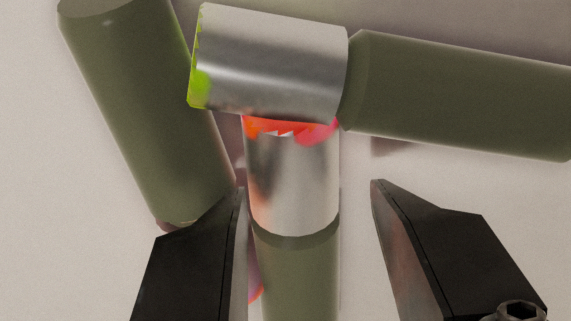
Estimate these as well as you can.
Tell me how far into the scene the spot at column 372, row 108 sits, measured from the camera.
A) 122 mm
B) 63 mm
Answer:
A) 122 mm
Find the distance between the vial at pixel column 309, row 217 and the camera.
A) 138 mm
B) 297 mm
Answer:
A) 138 mm
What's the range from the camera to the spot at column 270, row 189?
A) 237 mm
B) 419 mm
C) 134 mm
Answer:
C) 134 mm
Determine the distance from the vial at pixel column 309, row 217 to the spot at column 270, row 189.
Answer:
11 mm.
